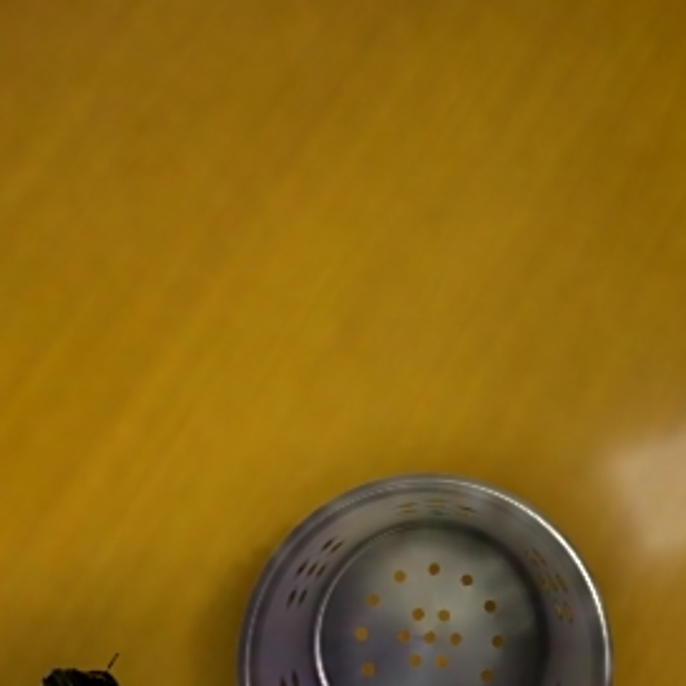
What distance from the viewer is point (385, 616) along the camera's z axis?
15.1cm

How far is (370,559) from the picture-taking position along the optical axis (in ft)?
0.514

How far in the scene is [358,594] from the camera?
15.4cm

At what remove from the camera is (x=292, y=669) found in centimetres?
13.8

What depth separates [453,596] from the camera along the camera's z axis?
0.492 feet

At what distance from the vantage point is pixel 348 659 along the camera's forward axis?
149 mm

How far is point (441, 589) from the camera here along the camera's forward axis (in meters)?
0.151

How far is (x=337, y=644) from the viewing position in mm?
151
